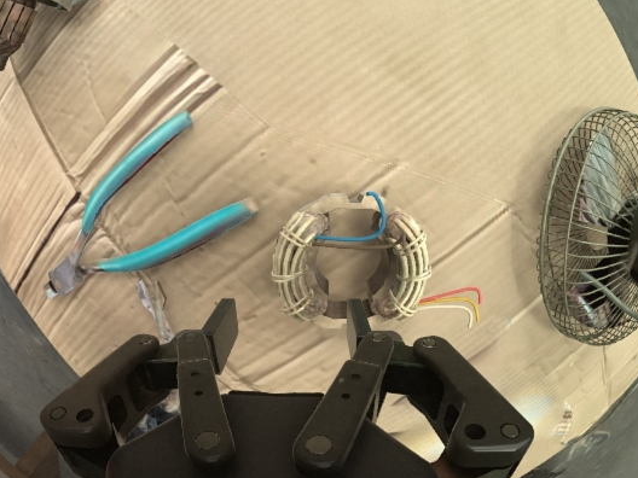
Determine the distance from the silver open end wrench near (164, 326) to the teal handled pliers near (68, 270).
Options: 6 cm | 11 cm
11 cm

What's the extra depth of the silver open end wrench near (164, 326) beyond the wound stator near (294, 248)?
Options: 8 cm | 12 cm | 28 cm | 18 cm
8 cm

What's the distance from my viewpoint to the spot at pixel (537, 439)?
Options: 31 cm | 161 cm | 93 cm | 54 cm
31 cm

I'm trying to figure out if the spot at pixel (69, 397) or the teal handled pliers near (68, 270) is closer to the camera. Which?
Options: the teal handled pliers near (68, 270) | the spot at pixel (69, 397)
the spot at pixel (69, 397)

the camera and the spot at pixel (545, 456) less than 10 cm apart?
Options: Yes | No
No

